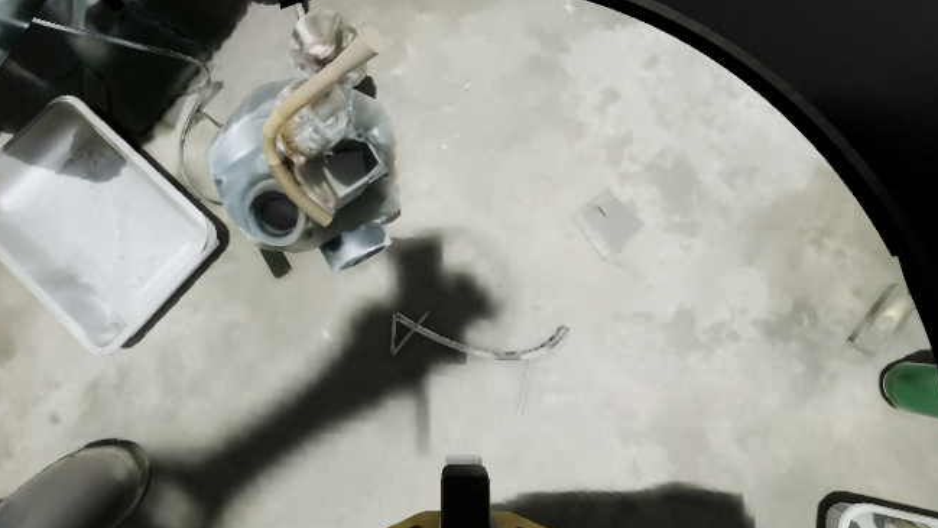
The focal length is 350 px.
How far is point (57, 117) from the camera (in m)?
0.496
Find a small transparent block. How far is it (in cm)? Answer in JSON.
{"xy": [879, 327], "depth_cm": 46.7}
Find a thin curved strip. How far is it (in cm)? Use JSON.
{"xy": [561, 331], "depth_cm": 46.7}
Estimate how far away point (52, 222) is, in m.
0.513
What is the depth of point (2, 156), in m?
0.480
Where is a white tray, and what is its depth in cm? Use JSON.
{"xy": [122, 265], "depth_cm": 50.4}
